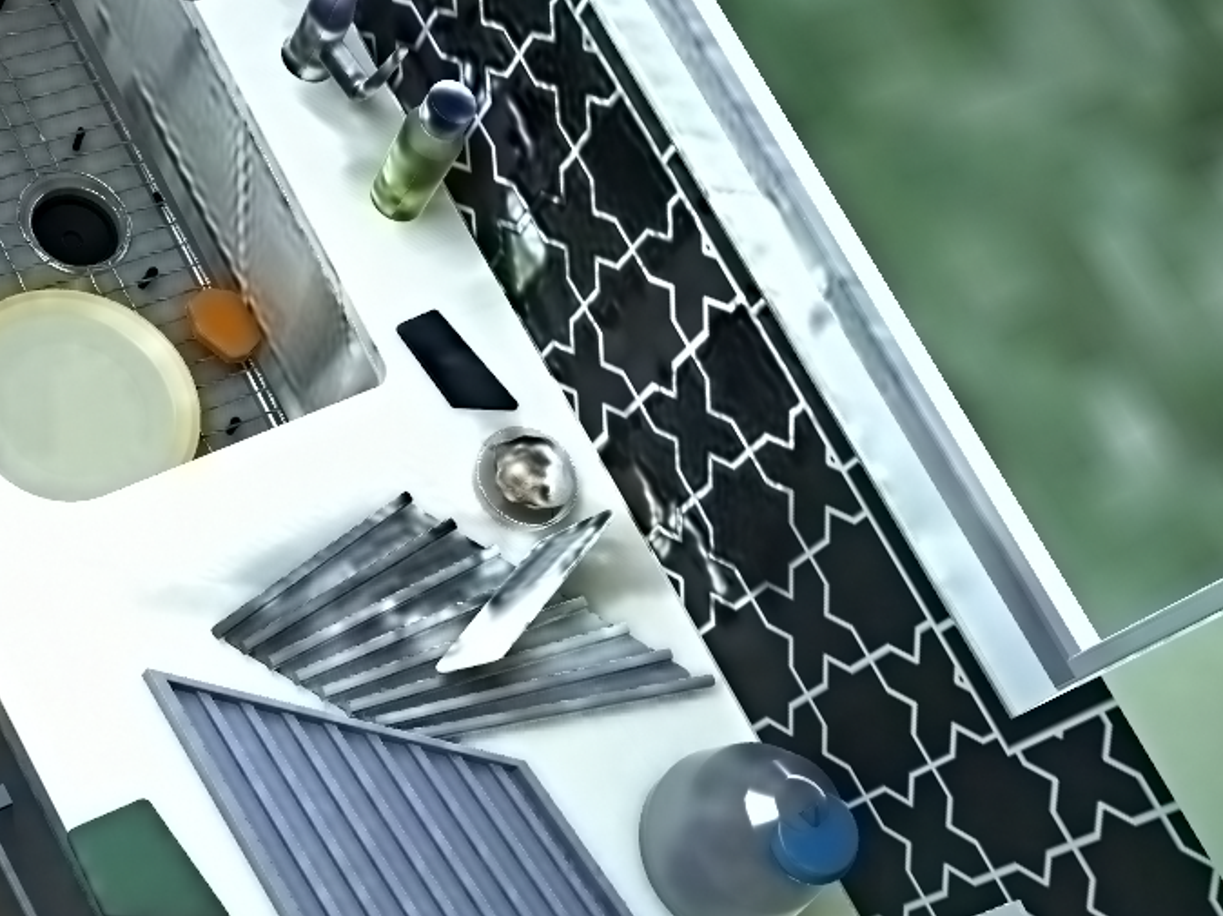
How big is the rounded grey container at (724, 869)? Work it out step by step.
Real size ≈ 19.3 cm
Edges: (662, 902), (819, 767)
Size in pixels = √((819 − 662)² + (902 − 767)²) = 207 px
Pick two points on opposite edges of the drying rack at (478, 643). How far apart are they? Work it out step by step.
Real size ≈ 21.1 cm
Edges: (437, 518), (477, 731)
Size in pixels = √((477 − 437)² + (731 − 518)²) = 217 px
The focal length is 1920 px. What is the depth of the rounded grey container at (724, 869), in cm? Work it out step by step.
Depth = focal length × real size / size in pixels = 1920 × 19.3 / 207 = 179.0 cm
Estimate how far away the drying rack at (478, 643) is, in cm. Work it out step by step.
Depth = focal length × real size / size in pixels = 1920 × 21.1 / 217 = 186.7 cm
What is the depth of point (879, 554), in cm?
164.5
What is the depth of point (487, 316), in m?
1.948
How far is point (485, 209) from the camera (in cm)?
193.8
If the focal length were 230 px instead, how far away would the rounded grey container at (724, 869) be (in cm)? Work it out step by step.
Depth = focal length × real size / size in pixels = 230 × 19.3 / 207 = 21.4 cm
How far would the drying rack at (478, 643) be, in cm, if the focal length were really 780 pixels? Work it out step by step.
Depth = focal length × real size / size in pixels = 780 × 21.1 / 217 = 75.8 cm
